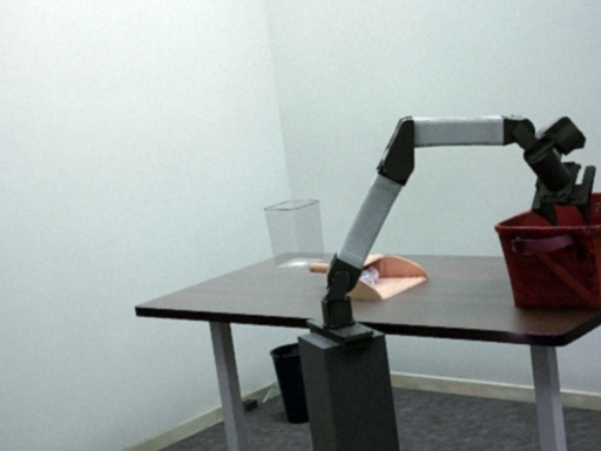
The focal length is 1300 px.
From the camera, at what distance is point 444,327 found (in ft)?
8.851

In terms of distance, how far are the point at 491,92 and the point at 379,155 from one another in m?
0.521

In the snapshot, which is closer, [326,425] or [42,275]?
[326,425]

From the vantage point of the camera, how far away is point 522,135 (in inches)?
103.22

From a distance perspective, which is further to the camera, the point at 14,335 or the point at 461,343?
the point at 461,343

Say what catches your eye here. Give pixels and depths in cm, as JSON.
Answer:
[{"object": "clear bin", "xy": [285, 231], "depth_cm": 347.1}]

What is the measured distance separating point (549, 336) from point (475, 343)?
1958 millimetres

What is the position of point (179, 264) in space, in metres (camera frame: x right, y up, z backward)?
(-0.417, -0.135, -4.475)

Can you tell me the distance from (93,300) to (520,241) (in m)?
1.952

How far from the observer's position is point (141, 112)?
4340 millimetres

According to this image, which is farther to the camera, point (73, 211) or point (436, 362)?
point (436, 362)

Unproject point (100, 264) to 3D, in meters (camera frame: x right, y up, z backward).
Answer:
(-0.649, -0.127, -4.216)

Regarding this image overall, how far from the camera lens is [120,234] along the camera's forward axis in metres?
4.278

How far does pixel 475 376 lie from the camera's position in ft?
14.816

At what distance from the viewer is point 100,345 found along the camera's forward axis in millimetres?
4220

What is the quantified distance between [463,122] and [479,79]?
1652 mm

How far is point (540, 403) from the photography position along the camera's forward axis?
2737mm

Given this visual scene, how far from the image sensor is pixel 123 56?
428.0 centimetres
